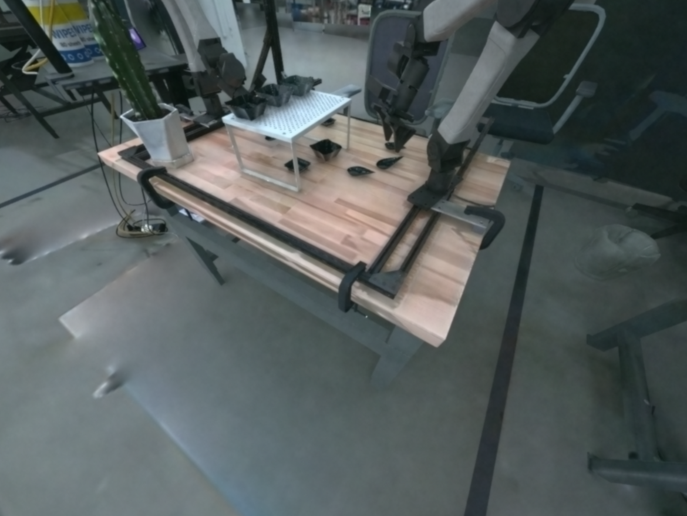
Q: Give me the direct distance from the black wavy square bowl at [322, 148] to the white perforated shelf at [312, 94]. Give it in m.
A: Around 0.155 m.
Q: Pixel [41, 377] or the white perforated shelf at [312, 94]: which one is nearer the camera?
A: The white perforated shelf at [312, 94].
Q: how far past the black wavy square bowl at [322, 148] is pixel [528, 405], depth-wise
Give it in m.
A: Around 0.239 m.
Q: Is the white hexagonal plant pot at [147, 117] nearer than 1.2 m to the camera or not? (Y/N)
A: Y.
